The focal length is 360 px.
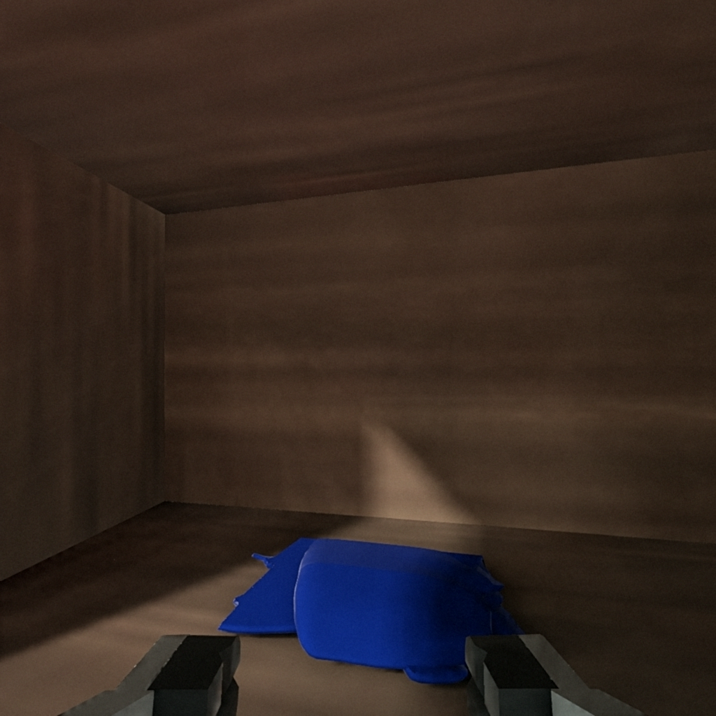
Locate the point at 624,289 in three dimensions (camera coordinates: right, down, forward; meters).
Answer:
(0.238, -0.061, 0.324)

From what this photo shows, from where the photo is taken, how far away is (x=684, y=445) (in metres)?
0.311

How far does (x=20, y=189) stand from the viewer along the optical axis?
0.924ft

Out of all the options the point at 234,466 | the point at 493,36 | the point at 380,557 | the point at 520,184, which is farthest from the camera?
the point at 234,466

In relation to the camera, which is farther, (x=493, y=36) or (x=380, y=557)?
(x=380, y=557)

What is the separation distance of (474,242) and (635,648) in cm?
31.2

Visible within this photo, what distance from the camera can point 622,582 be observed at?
0.830 feet

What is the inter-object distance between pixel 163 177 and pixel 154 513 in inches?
13.38

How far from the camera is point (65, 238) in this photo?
1.033ft

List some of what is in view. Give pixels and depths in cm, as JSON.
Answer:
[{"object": "blue cloth", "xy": [389, 625], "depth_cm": 19.0}]

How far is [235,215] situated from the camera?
0.410 m

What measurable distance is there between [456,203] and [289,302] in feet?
0.648

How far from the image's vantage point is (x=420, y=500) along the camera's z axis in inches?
14.10

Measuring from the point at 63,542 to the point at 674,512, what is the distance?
0.521 meters

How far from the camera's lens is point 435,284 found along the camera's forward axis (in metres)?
0.360

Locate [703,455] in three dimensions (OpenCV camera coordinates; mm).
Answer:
(292, 83, 308)

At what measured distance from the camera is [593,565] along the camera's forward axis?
0.901 ft

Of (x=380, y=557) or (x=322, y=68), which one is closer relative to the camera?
(x=322, y=68)
